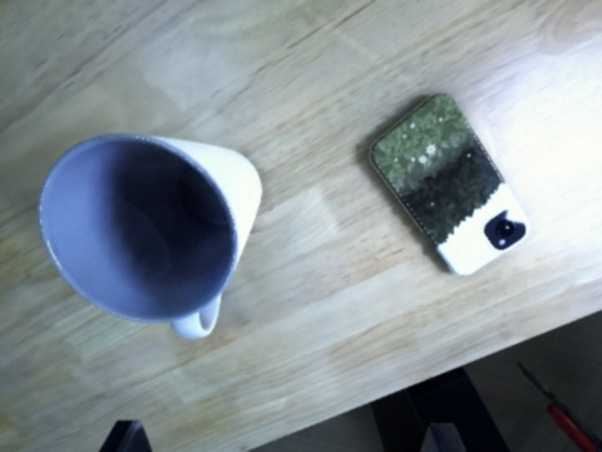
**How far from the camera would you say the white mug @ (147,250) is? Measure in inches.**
6.7

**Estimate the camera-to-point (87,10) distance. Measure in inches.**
8.0

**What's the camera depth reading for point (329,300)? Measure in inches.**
10.6

